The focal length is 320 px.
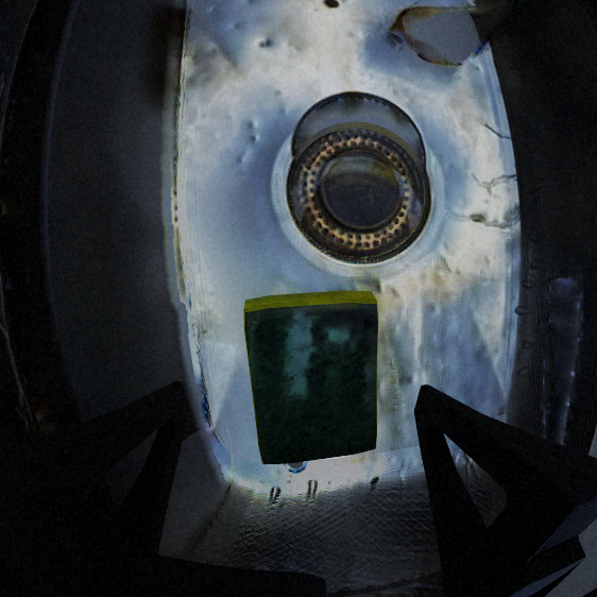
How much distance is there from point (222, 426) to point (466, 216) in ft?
0.756

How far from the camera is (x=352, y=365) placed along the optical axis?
18.8cm

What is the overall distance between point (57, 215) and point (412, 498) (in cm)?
26.9

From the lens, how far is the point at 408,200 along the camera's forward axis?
19.6 centimetres

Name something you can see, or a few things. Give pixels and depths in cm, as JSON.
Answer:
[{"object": "sink drain strainer", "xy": [333, 197], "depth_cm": 19.2}]

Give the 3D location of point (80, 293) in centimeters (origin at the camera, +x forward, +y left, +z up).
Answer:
(11.5, 9.3, 0.3)

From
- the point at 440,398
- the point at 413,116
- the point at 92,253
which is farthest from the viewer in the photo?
the point at 413,116

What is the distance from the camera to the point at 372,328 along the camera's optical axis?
0.181 metres

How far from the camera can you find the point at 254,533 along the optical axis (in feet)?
0.566

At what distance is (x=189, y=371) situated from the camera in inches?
8.10

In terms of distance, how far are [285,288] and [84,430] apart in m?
0.154

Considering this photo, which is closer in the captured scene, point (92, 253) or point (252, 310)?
point (92, 253)

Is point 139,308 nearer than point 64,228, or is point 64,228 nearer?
point 64,228

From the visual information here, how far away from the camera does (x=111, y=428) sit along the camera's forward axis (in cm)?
6.4

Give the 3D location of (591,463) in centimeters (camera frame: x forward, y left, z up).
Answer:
(3.9, -6.0, -3.3)

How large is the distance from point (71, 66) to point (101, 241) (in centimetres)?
8.6

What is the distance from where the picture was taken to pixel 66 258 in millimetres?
106

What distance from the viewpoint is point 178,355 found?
0.659ft
